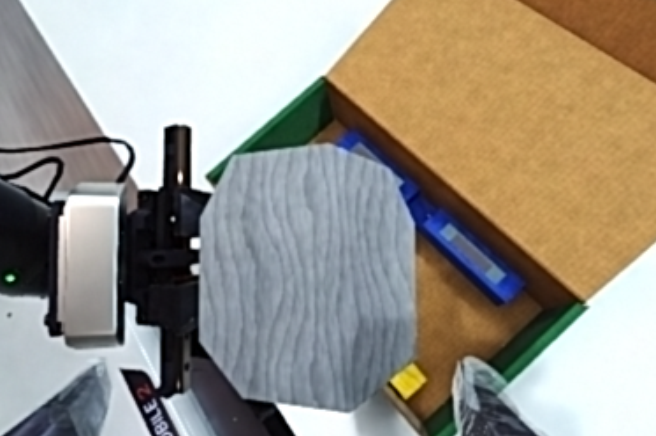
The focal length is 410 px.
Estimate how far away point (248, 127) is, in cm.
52.7
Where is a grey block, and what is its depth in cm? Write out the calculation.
Pixel: (296, 234)
Opposite edges: (307, 146), (307, 407)
Size in pixels = 407 - 146 = 261 px
Real size ~ 8.9 cm
Distance from the camera = focal length * real size / size in pixels = 410 * 8.9 / 261 = 14.0 cm
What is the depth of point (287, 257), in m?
0.142
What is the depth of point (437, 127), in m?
0.377
